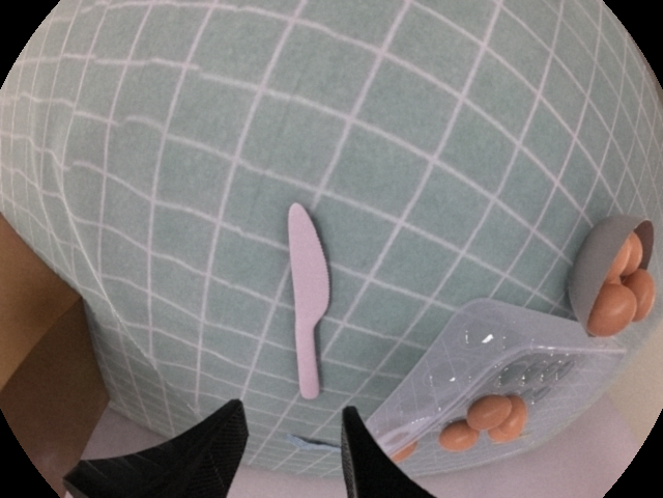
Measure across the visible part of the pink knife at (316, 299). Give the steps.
True size: about 2.0 cm
Edge pixels: (295, 301), (328, 299)
Apparent size = sqrt((328 - 295)^2 + (301 - 299)^2) = 33 px
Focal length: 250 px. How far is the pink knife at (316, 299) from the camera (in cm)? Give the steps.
Depth = focal length * true size / apparent size = 250 * 2.0 / 33 = 15.2 cm
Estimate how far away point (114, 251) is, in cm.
13.8
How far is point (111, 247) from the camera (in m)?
0.136
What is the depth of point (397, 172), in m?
0.124
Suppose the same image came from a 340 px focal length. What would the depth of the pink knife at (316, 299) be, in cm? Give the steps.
Depth = focal length * true size / apparent size = 340 * 2.0 / 33 = 20.6 cm
